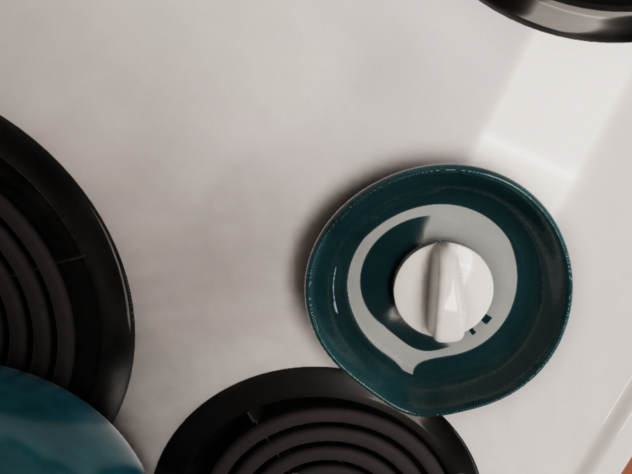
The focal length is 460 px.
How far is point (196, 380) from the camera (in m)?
0.254
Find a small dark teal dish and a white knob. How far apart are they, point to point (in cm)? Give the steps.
Small dark teal dish: at (338, 265), depth ≈ 23.4 cm
White knob: at (428, 300), depth ≈ 22.9 cm
Difference across the image ≈ 4.8 cm
Depth difference = 23.4 − 22.9 = 0.5 cm
Straight-line distance = √(difference across the image² + depth difference²) = √(4.8² + 0.5²) = 4.8 cm
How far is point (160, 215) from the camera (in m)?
0.236
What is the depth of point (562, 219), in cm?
23.8
